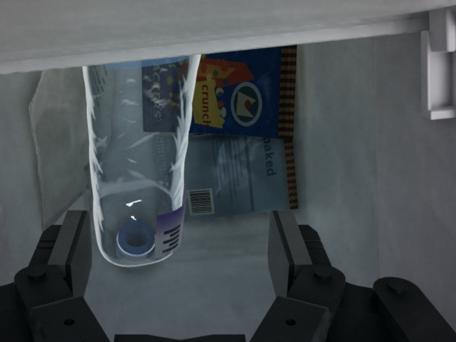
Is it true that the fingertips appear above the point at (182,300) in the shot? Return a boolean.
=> True
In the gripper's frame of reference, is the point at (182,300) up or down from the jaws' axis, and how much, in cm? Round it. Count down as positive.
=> +14
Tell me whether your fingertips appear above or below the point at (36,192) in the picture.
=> Below
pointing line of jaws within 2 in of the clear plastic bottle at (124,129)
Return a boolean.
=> True
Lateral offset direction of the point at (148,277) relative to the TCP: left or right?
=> left
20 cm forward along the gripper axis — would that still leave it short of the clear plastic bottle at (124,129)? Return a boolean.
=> False
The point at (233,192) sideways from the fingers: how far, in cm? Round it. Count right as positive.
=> +4
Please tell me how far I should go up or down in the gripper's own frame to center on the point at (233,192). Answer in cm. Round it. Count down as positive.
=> +9
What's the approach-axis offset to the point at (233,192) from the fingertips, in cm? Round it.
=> 23
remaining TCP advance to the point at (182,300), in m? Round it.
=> 0.17
